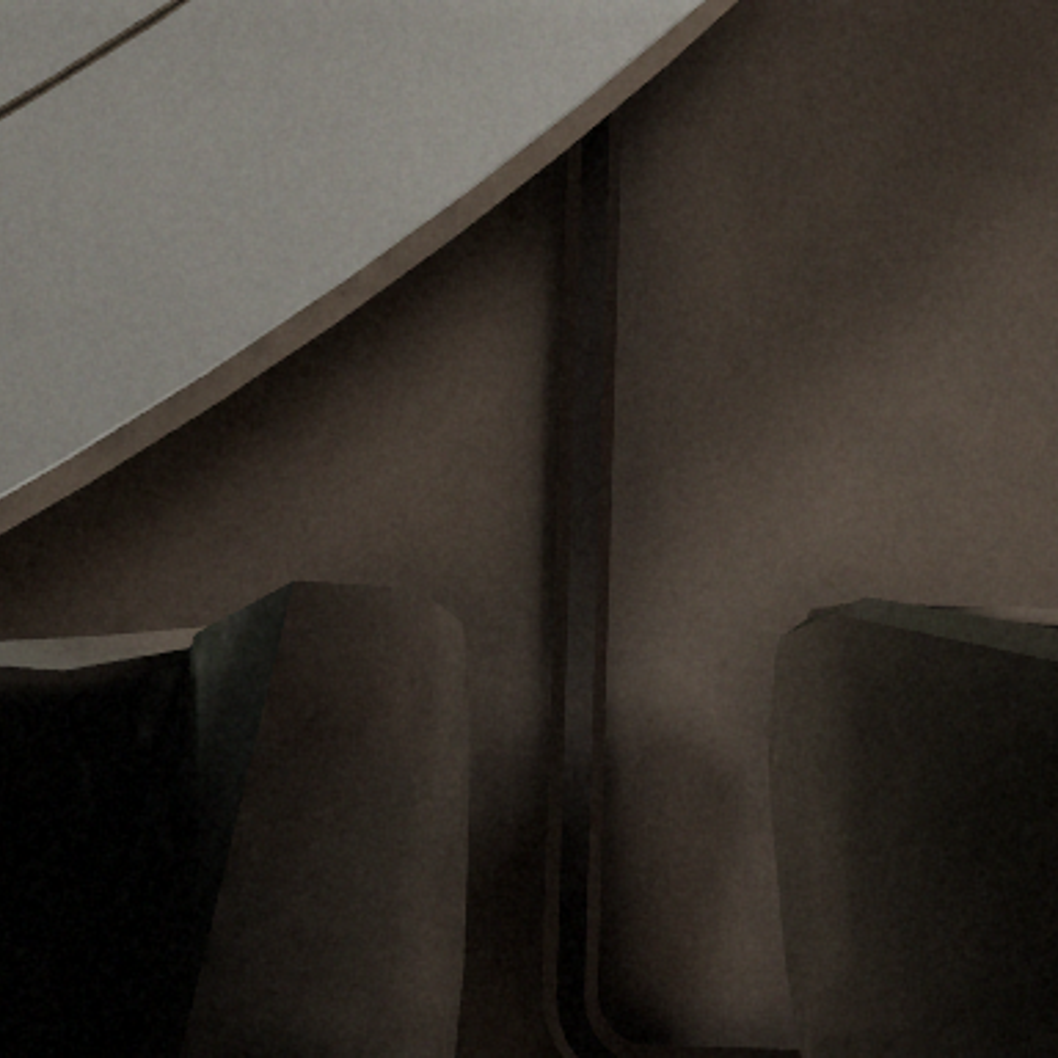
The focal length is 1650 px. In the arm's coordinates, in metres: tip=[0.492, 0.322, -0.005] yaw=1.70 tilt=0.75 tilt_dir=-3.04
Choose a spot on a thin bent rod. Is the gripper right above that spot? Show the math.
Thin bent rod: pixel (571, 602)
Where the gripper would land: (595, 595)
Offset right in the picture ≈ -0.001 m
Offset up in the picture ≈ -0.001 m
Picture right, in the arm's axes = (cos(yaw), sin(yaw)) = (cos(1.70), sin(1.70)) = (-0.129, 0.992)
Picture up, in the arm's axes = (-sin(yaw), cos(yaw)) = (-0.992, -0.129)
Move = offset right × picture right + offset up × picture up = -0.001 × (-0.129, 0.992) + (-0.001) × (-0.992, -0.129) = (0.001, -0.001) m
New position = tip + move = (0.492, 0.322) + (0.001, -0.001) = (0.493, 0.321) m
Distance to move = √(0.001² + (-0.001)²) = 0.001 m
Lined up (within 0.02 m)? 0.001 < 0.02, so yes
